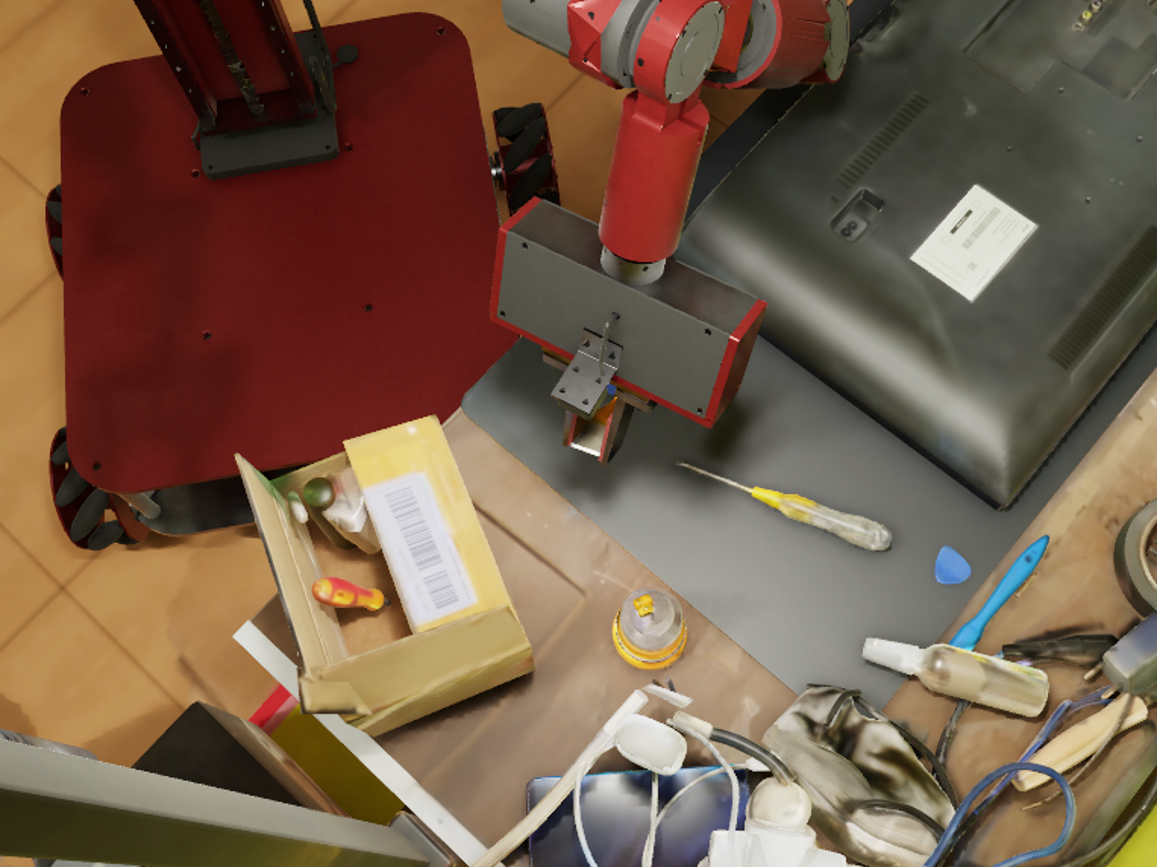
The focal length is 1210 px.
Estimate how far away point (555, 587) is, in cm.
93.2
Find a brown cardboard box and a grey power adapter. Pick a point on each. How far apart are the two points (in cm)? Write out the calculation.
Brown cardboard box: pixel (445, 567), depth ~ 82.6 cm
Grey power adapter: pixel (1151, 654), depth ~ 86.5 cm
Offset in the image plane ~ 50.6 cm
Depth offset = 86.5 - 82.6 = 3.9 cm
Straight-line distance = sqrt(offset in the image plane**2 + depth offset**2) = sqrt(50.6**2 + 3.9**2) = 50.8 cm
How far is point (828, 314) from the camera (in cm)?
94.9
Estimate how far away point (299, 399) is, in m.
1.408
